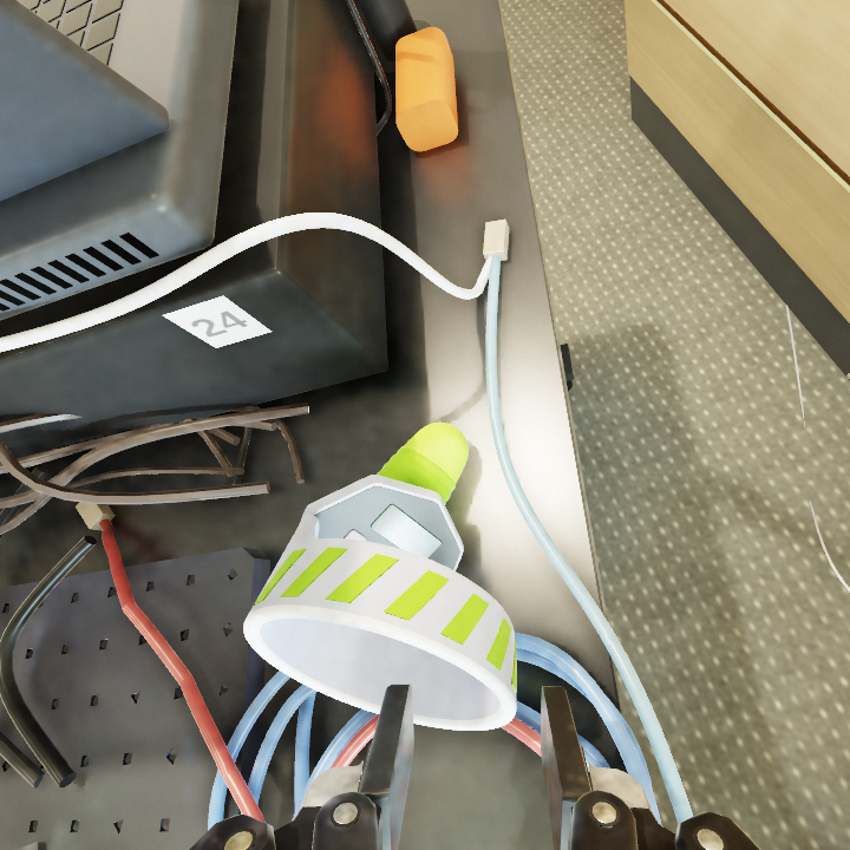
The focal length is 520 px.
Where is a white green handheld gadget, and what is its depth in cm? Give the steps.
Pixel: (393, 570)
Opposite edges: (243, 630), (463, 576)
Size in pixels = sqrt((463 - 243)**2 + (630 - 576)**2) = 227 px
Actual size ~ 6.7 cm
Depth = focal length * actual size / size in pixels = 520 * 6.7 / 227 = 15.3 cm
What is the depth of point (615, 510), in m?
0.94
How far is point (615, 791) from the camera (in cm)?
11.2
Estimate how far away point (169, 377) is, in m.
0.25
